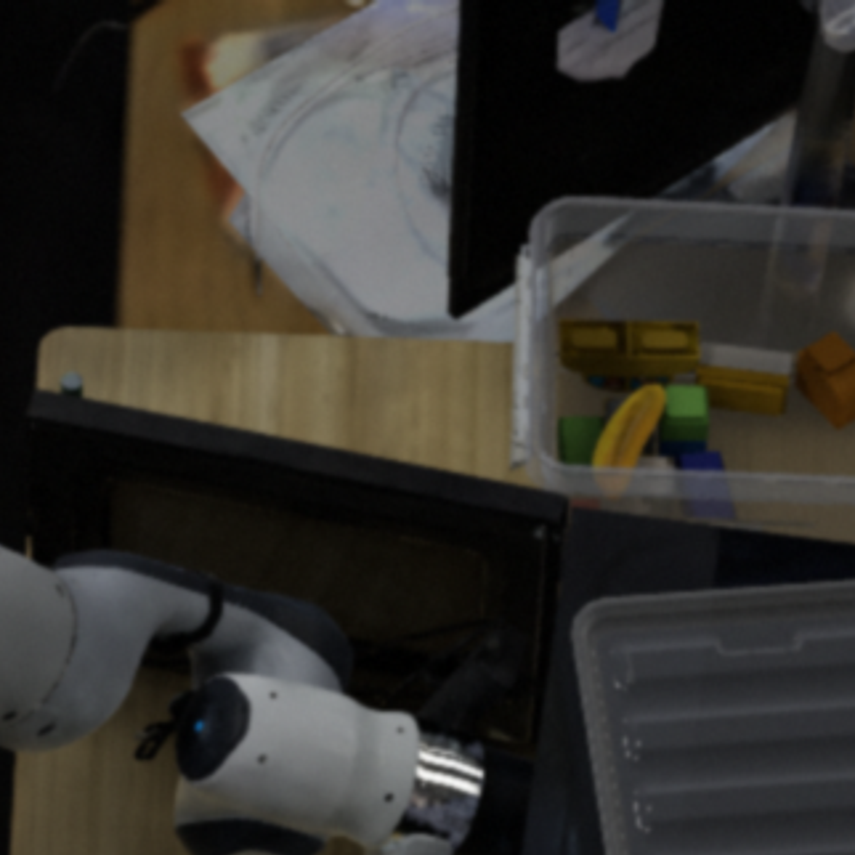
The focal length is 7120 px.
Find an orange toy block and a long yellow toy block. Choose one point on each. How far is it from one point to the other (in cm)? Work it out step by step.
Orange toy block: pixel (832, 367), depth ≈ 486.7 cm
Long yellow toy block: pixel (625, 367), depth ≈ 487.4 cm
Gap across the image ≈ 14.1 cm
Depth gap = 487.4 - 486.7 = 0.7 cm
Distance = sqrt(gap across the image^2 + depth gap^2) = sqrt(14.1^2 + 0.7^2) = 14.1 cm
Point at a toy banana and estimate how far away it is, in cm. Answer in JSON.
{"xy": [612, 450], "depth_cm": 479.7}
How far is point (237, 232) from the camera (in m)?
5.176
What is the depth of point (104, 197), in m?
6.141
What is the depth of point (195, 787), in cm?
440.5
